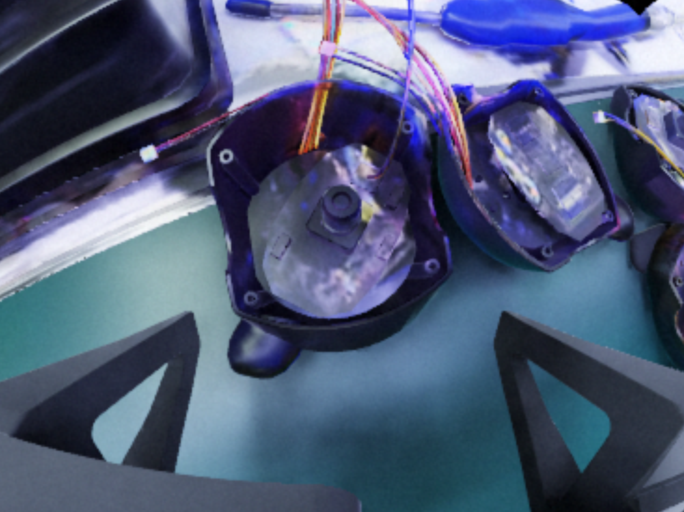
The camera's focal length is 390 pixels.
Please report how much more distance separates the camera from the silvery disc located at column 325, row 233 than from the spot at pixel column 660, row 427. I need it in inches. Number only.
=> 3.1
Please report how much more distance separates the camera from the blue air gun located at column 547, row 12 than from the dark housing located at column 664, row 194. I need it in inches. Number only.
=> 0.9
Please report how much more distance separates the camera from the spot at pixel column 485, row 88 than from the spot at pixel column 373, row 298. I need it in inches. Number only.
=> 1.2
